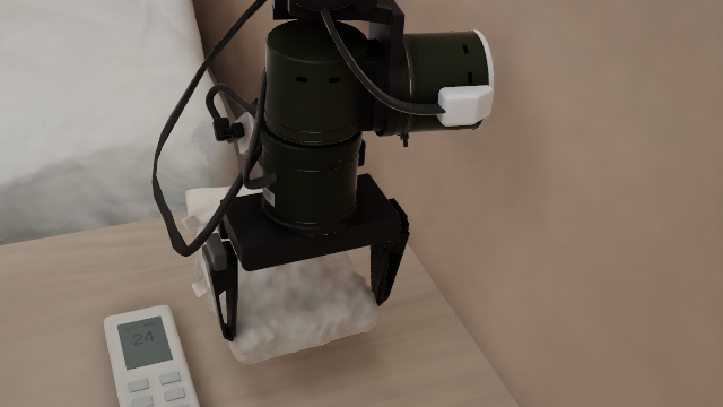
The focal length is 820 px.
**Question:** How far is the spot at [104, 254] from where the picture was taken? Tell me briefly.
**Answer:** Roughly 71.8 cm.

**Question:** How far is the spot at [211, 103] from where the picture was taken? Tell me briefly.
**Answer:** Roughly 55.3 cm.

**Question:** How far is the remote control at pixel [149, 341] from where the picture was taken? Tell me briefly.
**Answer:** Roughly 60.9 cm.

